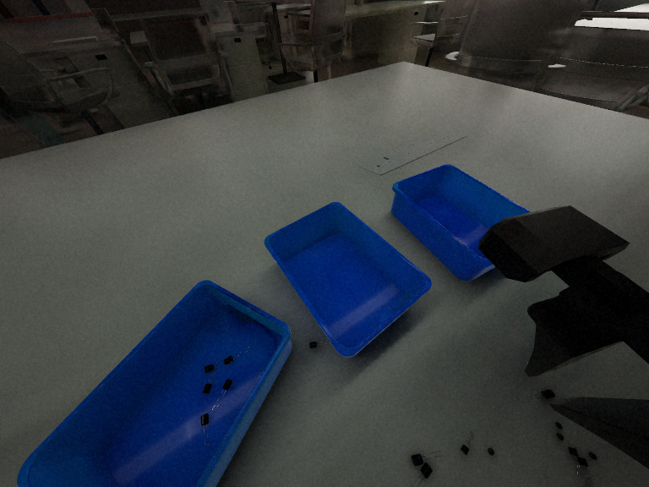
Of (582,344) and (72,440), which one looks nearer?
(582,344)

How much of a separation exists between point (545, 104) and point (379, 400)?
3.055ft

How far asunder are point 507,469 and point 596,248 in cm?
19.1

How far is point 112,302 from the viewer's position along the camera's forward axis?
27.4 cm

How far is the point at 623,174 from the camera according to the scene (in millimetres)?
393

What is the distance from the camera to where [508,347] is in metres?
0.221

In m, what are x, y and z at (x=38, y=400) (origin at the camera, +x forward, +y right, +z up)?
(0.210, -0.295, -0.162)

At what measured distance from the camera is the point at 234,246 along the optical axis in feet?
1.066

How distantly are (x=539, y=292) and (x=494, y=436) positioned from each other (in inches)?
7.13

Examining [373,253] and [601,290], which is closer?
[601,290]

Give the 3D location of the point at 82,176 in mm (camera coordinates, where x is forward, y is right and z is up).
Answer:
(475, -565, 157)

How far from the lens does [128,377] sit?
185 mm

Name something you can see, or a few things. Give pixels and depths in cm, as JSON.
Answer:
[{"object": "blue plastic bin", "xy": [366, 278], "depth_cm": 27.7}]

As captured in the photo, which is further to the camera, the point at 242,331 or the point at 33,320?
the point at 33,320

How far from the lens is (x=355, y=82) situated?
82.5 centimetres

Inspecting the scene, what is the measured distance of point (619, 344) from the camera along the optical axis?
21.8 centimetres

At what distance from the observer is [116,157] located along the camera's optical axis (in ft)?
1.716

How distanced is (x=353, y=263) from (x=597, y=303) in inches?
8.35
